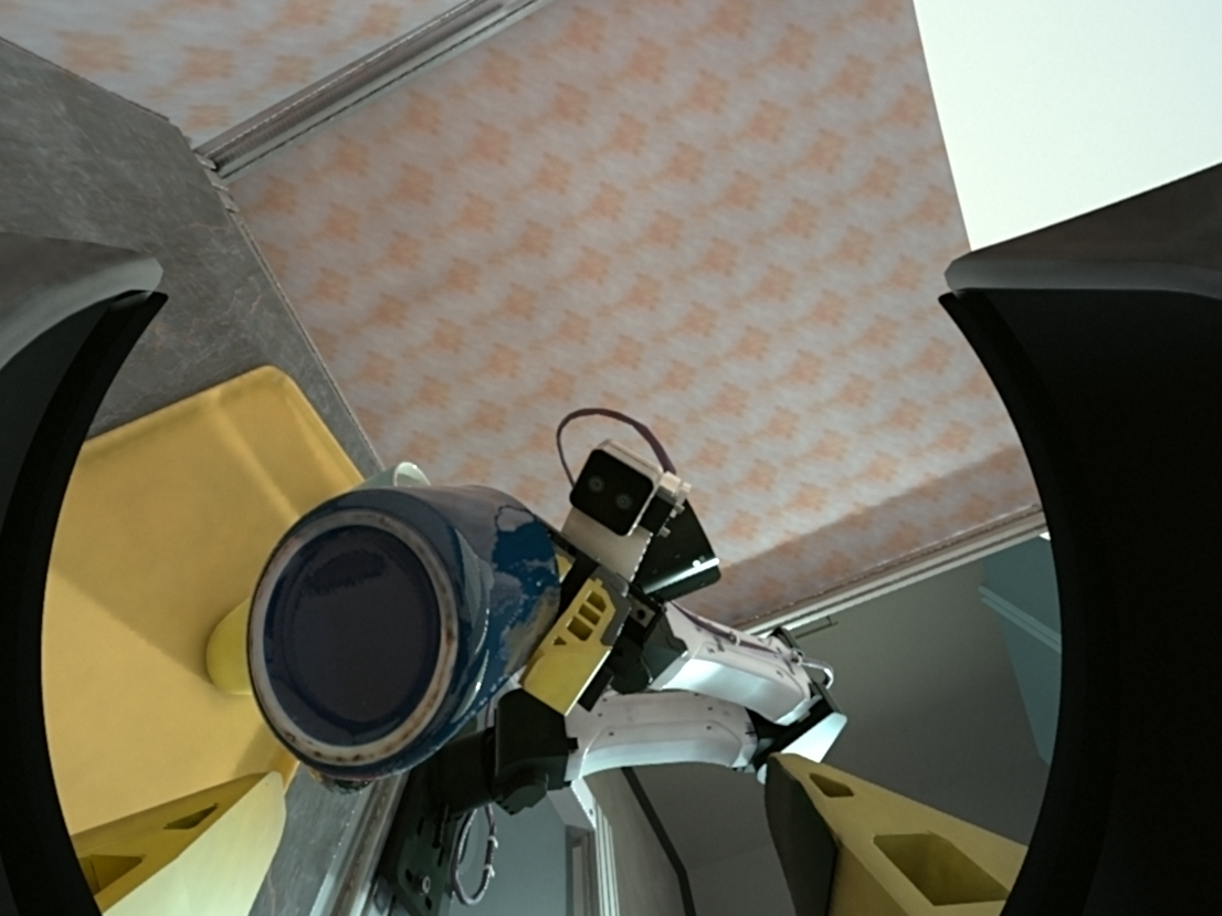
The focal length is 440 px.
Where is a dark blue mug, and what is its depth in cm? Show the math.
Location: (429, 570)
Edges: (297, 519), (483, 706)
Span in pixels = √((483 - 297)² + (706 - 519)²) = 264 px
Real span ≈ 8.1 cm
Depth = focal length · real span / span in pixels = 440 · 8.1 / 264 = 13.5 cm
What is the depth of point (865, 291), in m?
0.663
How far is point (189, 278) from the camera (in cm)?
44.7
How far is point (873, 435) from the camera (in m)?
0.712
